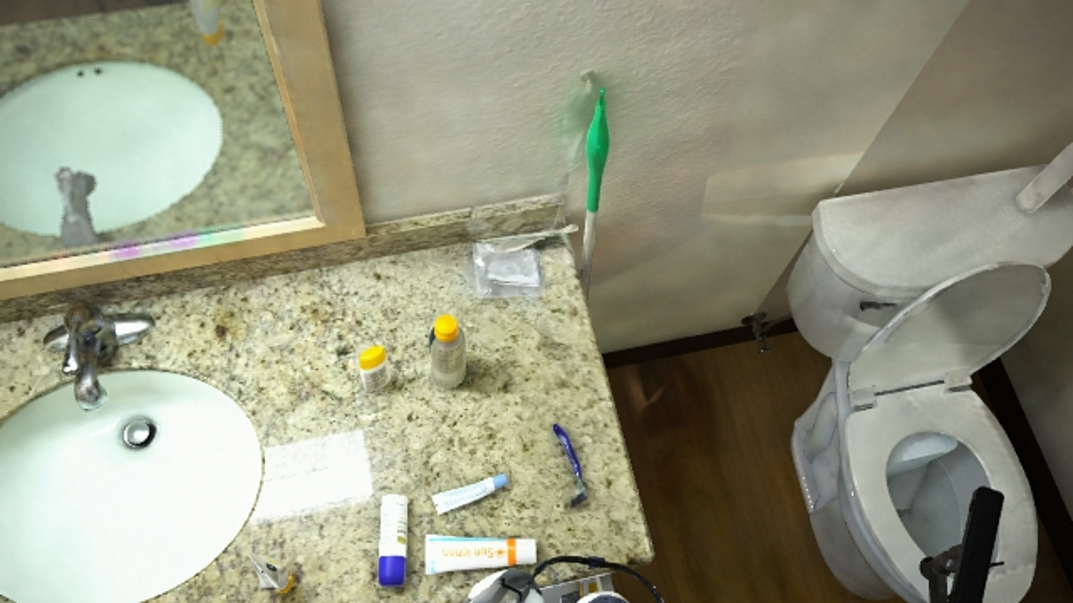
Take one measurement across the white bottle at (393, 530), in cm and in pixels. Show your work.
True size: about 8.2 cm
Edges: (393, 494), (393, 554)
Size in pixels = 554 - 494 = 60 px
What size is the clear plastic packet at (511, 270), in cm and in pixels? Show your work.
True size: about 10.6 cm
Edges: (474, 270), (541, 270)
Size in pixels = 541 - 474 = 67 px
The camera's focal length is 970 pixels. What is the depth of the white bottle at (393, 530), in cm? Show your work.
Depth = focal length * true size / size in pixels = 970 * 8.2 / 60 = 132.6 cm
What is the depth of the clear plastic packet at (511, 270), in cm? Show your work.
Depth = focal length * true size / size in pixels = 970 * 10.6 / 67 = 153.5 cm
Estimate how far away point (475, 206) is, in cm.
150.9
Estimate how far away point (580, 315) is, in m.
1.532
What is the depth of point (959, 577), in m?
1.174
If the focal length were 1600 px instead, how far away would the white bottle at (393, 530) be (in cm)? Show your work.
Depth = focal length * true size / size in pixels = 1600 * 8.2 / 60 = 218.7 cm
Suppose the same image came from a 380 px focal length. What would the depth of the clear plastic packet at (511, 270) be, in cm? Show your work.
Depth = focal length * true size / size in pixels = 380 * 10.6 / 67 = 60.1 cm
